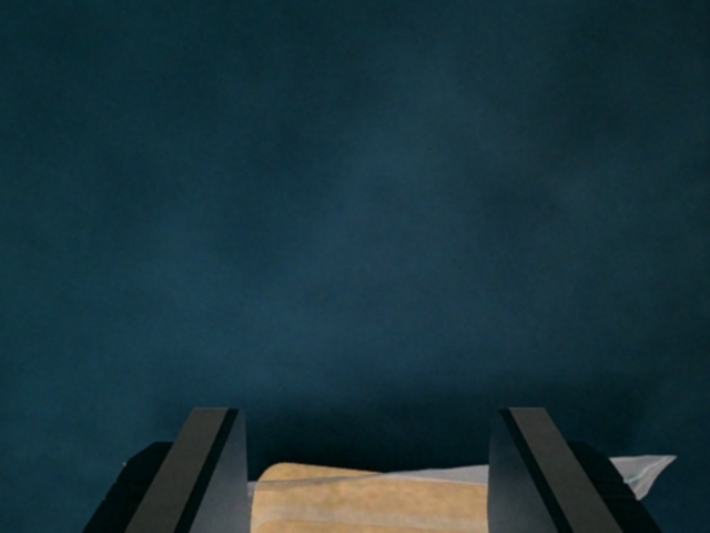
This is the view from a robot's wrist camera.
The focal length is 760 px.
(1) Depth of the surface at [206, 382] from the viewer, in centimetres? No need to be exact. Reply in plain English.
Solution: The camera is 18 centimeters from the surface at [206, 382].
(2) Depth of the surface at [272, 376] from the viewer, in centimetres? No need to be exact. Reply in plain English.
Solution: The camera is 18 centimeters from the surface at [272, 376].
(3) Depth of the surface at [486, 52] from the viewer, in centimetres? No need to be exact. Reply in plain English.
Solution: The camera is 15 centimeters from the surface at [486, 52].
